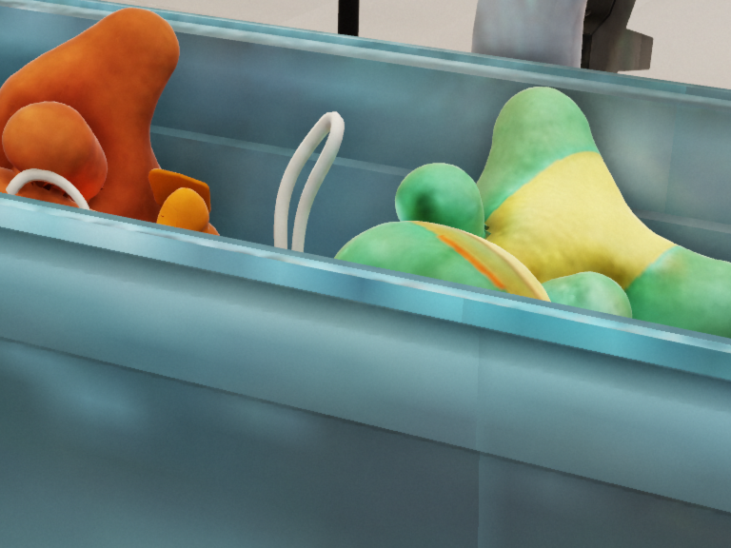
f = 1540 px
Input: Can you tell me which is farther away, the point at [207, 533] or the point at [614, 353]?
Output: the point at [207, 533]
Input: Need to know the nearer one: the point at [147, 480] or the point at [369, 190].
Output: the point at [147, 480]
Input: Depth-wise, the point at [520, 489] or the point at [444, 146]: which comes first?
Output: the point at [520, 489]
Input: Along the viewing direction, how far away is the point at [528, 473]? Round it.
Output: 19 cm
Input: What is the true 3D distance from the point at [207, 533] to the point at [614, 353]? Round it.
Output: 7 cm
